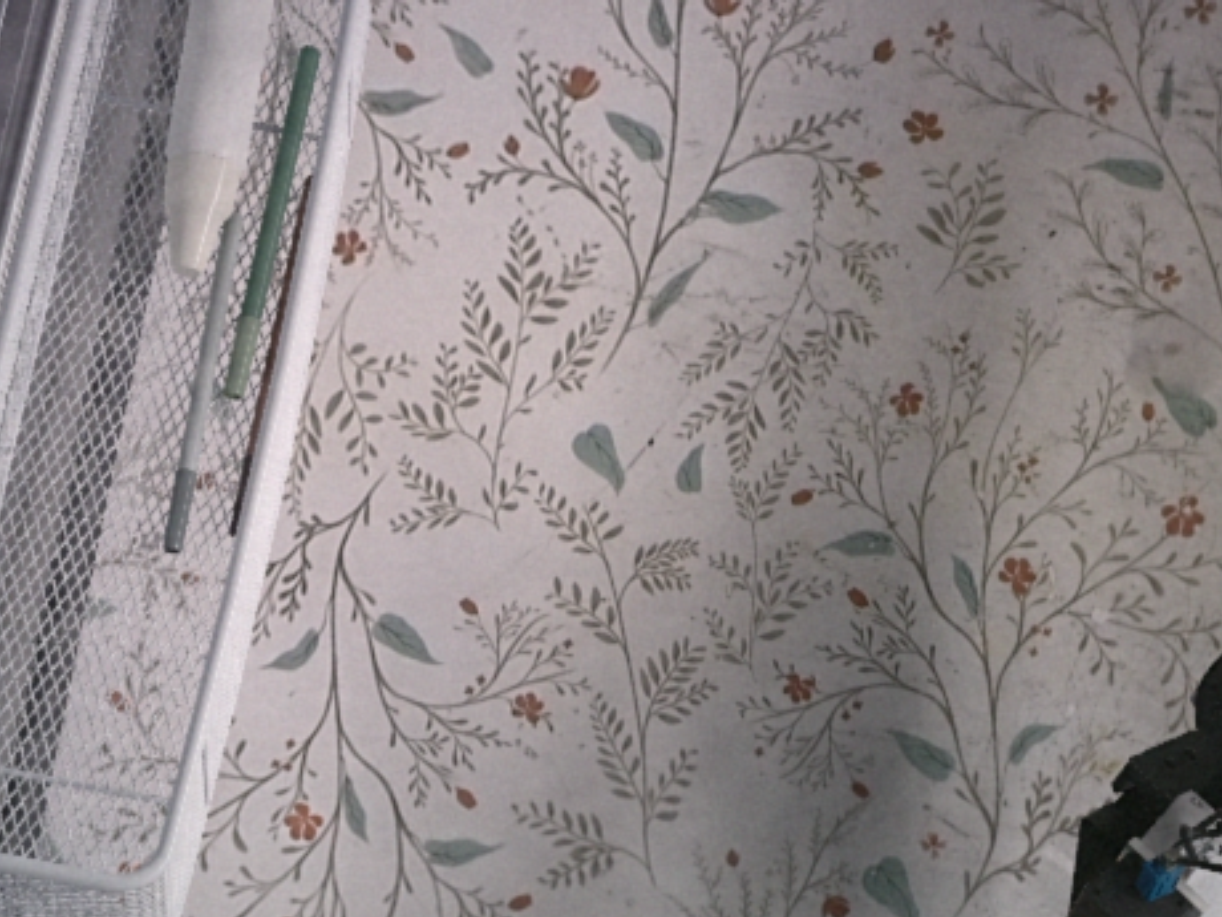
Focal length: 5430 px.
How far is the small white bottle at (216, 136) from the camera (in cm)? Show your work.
Physical size ≈ 2.9 cm
Endpoints: (170, 129), (249, 142)
Apparent size = √((249 - 170)² + (142 - 129)²) = 80 px
Depth = focal length · physical size / apparent size = 5430 · 2.9 / 80 = 196.8 cm
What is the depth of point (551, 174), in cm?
235.0
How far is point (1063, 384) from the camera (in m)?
2.319
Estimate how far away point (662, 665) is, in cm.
227.4
